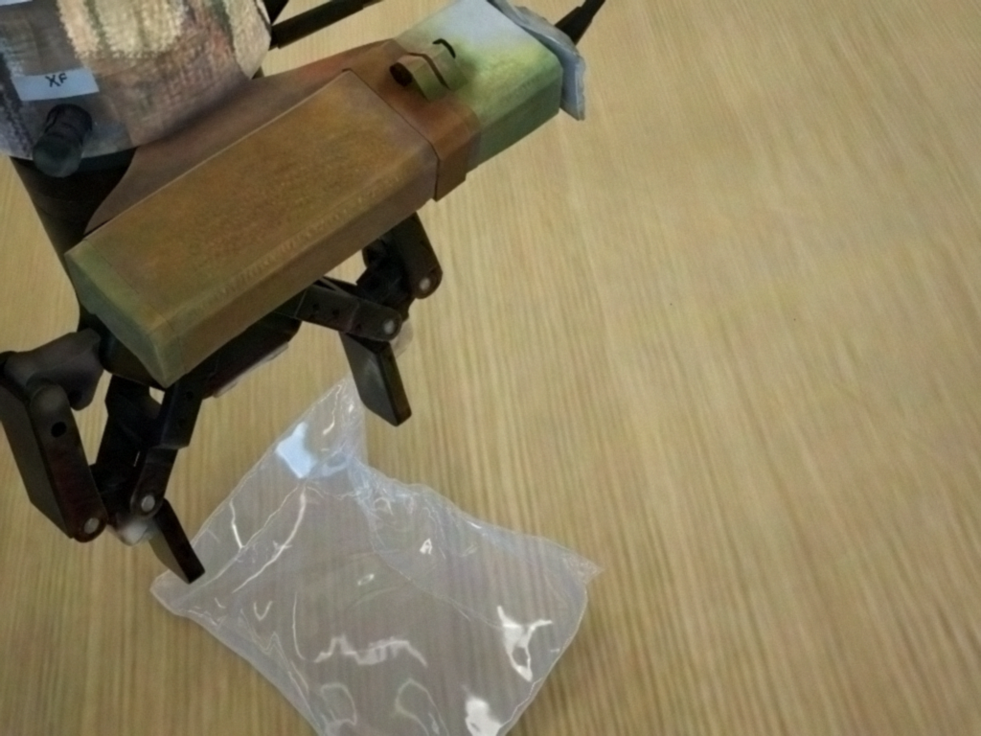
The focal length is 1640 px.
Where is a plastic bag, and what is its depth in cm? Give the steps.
Location: (350, 636)
Opposite edges: (293, 704), (452, 502)
Size in the image = √((452 - 293)² + (704 - 502)²) = 257 px
Actual size ≈ 9.2 cm
Distance = focal length × actual size / size in the image = 1640 × 9.2 / 257 = 58.7 cm
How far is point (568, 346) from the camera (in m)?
0.72
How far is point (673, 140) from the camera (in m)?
0.81
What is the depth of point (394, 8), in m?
0.97
